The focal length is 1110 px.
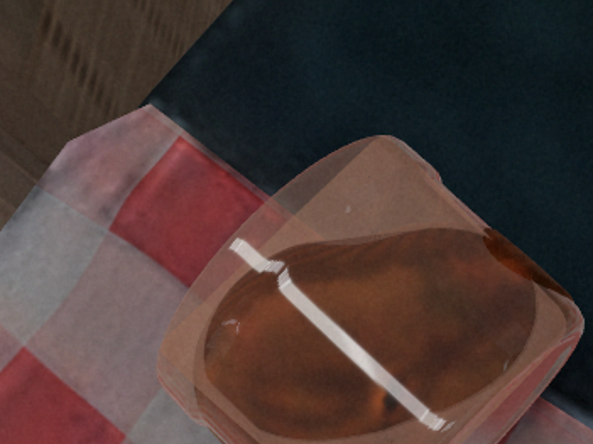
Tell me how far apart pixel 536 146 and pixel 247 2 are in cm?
10.2

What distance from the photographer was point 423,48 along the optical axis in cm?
33.9

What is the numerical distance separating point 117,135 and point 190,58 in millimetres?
33

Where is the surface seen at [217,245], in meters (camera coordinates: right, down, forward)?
(-0.023, 0.007, 0.327)

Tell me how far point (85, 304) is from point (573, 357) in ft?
0.460

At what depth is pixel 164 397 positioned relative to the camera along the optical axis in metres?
0.313

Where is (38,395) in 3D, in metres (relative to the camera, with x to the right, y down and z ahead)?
(-0.074, 0.050, 0.319)

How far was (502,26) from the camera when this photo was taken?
338 mm

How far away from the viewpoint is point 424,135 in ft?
1.080

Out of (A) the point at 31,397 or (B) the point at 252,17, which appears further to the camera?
(B) the point at 252,17

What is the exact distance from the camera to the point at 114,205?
0.336m

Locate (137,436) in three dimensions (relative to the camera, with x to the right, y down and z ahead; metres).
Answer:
(-0.044, 0.060, 0.310)

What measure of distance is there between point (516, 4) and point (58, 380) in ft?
0.581

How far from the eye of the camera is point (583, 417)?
11.59 inches

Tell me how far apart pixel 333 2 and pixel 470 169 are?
7.1 cm

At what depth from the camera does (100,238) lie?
13.10 inches

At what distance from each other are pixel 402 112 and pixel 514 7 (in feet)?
0.158

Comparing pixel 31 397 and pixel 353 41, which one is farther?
pixel 353 41

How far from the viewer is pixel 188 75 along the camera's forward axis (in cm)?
34.8

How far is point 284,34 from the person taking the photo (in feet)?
1.141
